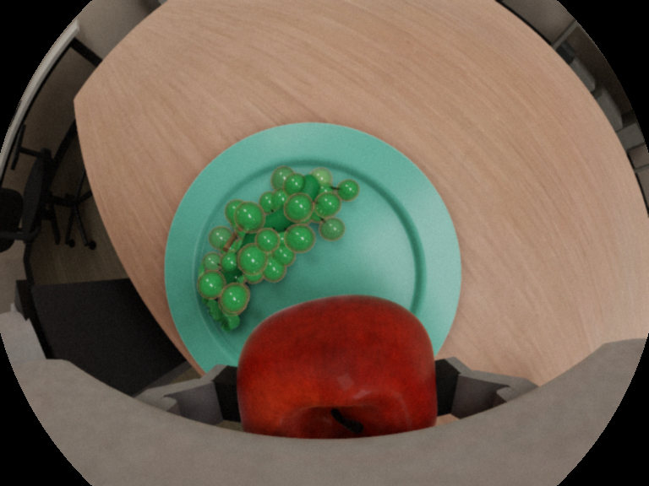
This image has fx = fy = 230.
Can you tell how far the spot at (172, 230) is from the camera?
Answer:
0.17 m.
which is nearer, the spot at (210, 380) or the spot at (119, 108)
Answer:
Going with the spot at (210, 380).
is the spot at (449, 283) more distant from the lens than the spot at (142, 229)
Answer:
No.
Depth to the spot at (405, 145), please.
Answer:
The spot at (405, 145) sits about 0.17 m away.
Quick one: depth of the spot at (413, 99)?
Answer:
About 0.18 m.
